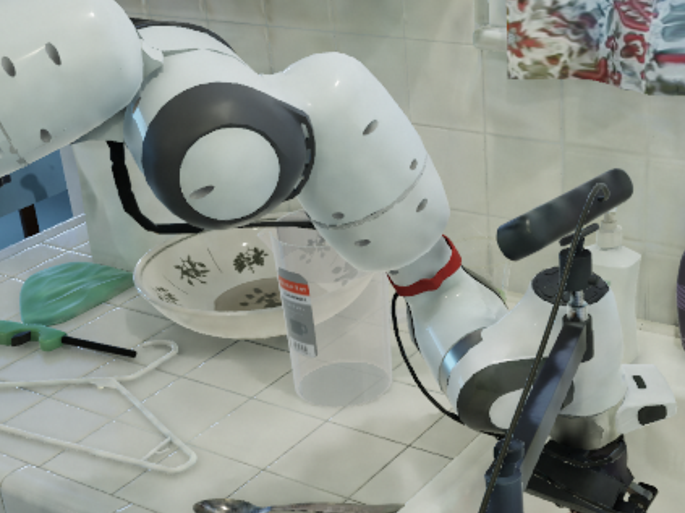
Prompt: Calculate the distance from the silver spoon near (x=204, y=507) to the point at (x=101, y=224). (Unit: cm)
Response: About 70 cm apart.

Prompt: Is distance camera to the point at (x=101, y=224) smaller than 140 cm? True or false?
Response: False.

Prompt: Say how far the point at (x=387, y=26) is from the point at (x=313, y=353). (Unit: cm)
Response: Close to 46 cm.

